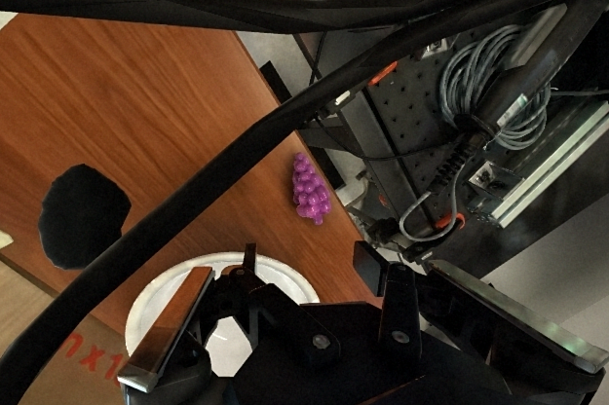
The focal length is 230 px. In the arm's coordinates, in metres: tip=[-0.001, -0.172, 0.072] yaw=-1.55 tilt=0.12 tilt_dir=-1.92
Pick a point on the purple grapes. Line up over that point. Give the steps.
Purple grapes: at (311, 191)
Where the gripper would land: (276, 204)
Error right in the picture ≈ 0.031 m
Error up in the picture ≈ 0.024 m
Picture right, in the arm's axes = (cos(yaw), sin(yaw)) = (cos(-1.55), sin(-1.55)) = (0.021, -1.000)
Picture up, in the arm's axes = (-sin(yaw), cos(yaw)) = (1.000, 0.021)
Move = error right × picture right + error up × picture up = 0.031 × (0.021, -1.000) + 0.024 × (1.000, 0.021) = (0.025, -0.030) m
Target = tip + move = (-0.001, -0.172) + (0.025, -0.030) = (0.024, -0.202) m
Length of the move = √(0.025² + (-0.030)²) = 0.039 m
Lined up before the move (within 0.02 m)? 0.039 ≥ 0.02, so no
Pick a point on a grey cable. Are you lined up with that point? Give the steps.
Grey cable: at (453, 180)
Where the gripper would land: (276, 204)
Error right in the picture ≈ 0.262 m
Error up in the picture ≈ 0.017 m
Picture right, in the arm's axes = (cos(yaw), sin(yaw)) = (cos(-1.55), sin(-1.55)) = (0.021, -1.000)
Picture up, in the arm's axes = (-sin(yaw), cos(yaw)) = (1.000, 0.021)
Move = error right × picture right + error up × picture up = 0.262 × (0.021, -1.000) + 0.017 × (1.000, 0.021) = (0.023, -0.262) m
Target = tip + move = (-0.001, -0.172) + (0.023, -0.262) = (0.022, -0.434) m
Length of the move = √(0.023² + (-0.262)²) = 0.263 m
Lined up (within 0.02 m)? 0.263 ≥ 0.02, so no
